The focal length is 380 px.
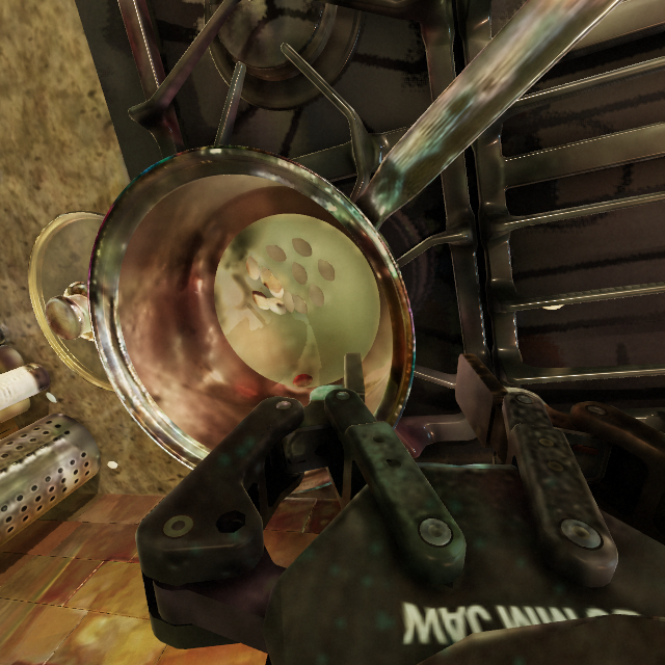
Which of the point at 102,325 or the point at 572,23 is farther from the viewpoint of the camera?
the point at 102,325

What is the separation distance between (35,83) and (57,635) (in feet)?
1.57

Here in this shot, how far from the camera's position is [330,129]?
0.29 meters

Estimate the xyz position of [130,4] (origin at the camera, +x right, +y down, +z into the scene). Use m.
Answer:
(-0.148, -0.239, 0.281)

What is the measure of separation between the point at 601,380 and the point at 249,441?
295 mm

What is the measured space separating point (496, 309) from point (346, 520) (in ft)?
0.71

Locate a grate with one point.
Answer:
[533,166]

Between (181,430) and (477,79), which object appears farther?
(181,430)

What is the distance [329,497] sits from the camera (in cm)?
40.3

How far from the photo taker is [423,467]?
93 mm

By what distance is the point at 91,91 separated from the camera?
340mm

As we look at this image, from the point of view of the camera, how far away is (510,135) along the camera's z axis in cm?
26.2

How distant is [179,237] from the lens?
0.24 meters

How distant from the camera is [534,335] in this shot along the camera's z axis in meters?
0.29

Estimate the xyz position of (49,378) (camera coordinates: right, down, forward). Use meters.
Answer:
(-0.342, 0.056, 0.465)

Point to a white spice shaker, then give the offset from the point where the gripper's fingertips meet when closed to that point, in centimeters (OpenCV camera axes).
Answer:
(17, 387), offset (-38.6, 4.3, 26.2)

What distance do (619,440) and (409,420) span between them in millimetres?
218

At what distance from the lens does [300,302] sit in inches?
10.46

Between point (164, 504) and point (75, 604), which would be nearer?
point (164, 504)

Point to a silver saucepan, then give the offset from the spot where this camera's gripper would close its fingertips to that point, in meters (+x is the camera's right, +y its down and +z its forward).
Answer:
(160, 328), offset (-0.148, -0.021, 0.089)
